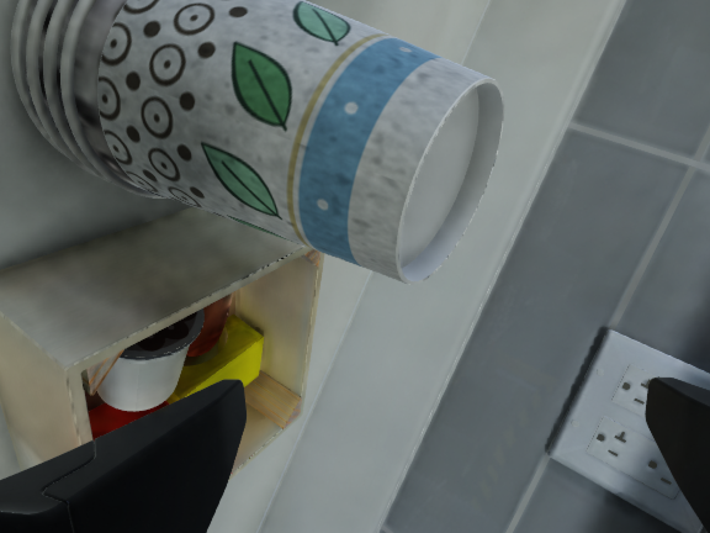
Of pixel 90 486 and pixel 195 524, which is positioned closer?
pixel 90 486

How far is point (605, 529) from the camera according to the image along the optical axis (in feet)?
1.281

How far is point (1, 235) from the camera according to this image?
0.615 ft

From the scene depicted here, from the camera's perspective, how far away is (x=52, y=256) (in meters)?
0.203

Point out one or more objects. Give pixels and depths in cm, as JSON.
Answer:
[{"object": "coffee pod", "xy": [153, 378], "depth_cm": 21.6}]

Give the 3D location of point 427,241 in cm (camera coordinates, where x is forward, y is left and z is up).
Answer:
(16.2, -2.4, 0.8)

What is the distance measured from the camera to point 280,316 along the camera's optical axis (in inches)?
11.50

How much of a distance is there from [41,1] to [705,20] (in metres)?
0.446

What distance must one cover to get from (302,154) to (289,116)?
1.0 cm

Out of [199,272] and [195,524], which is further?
[199,272]

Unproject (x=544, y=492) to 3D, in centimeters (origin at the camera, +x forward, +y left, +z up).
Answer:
(41.2, -15.8, -18.8)

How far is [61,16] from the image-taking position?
0.151 meters

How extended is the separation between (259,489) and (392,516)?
5.01 inches

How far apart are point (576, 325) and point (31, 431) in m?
0.374

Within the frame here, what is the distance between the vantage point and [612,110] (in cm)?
40.8

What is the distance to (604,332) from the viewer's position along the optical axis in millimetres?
400

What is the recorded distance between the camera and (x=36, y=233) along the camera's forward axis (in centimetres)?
19.8

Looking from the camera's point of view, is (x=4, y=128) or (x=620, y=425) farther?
(x=620, y=425)
